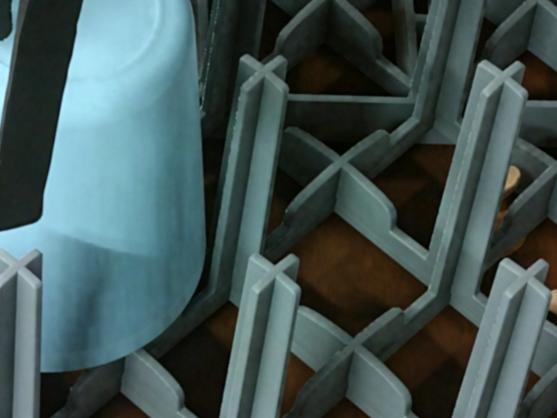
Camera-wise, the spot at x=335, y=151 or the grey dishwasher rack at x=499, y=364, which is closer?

The grey dishwasher rack at x=499, y=364.

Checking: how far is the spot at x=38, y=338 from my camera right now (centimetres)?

66.0 cm.

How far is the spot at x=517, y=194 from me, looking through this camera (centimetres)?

79.0 cm.

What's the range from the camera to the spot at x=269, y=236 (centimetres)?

75.2 cm.

